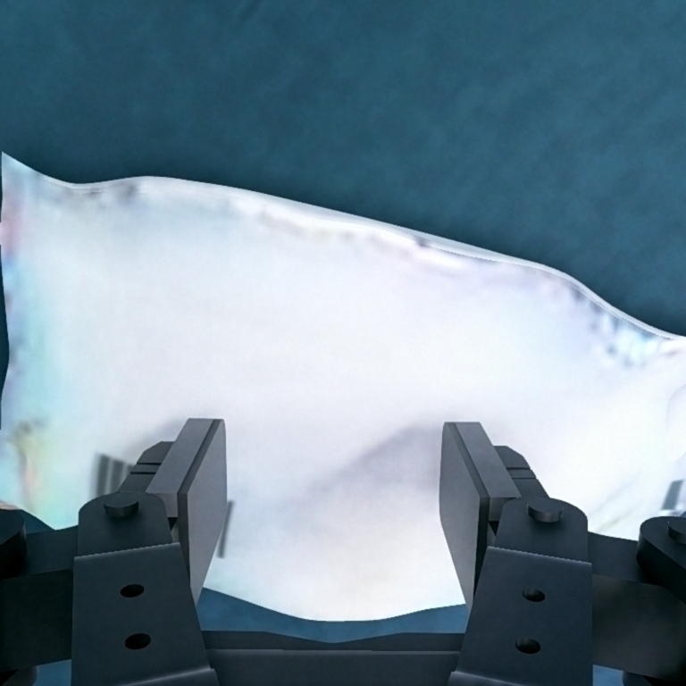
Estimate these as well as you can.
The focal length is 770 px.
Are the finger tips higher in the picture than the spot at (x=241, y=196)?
No.
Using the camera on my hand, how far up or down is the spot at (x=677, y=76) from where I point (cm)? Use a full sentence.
Relative to where the jaws point in the wrist view, the spot at (x=677, y=76) is 8 centimeters up.
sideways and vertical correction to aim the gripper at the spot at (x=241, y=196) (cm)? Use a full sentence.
The sideways and vertical offset from the gripper's axis to the spot at (x=241, y=196) is 2 centimeters left and 5 centimeters up.
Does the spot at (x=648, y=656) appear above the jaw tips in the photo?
No.
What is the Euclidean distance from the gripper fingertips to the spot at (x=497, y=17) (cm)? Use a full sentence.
The distance separating the spot at (x=497, y=17) from the fingertips is 10 centimeters.
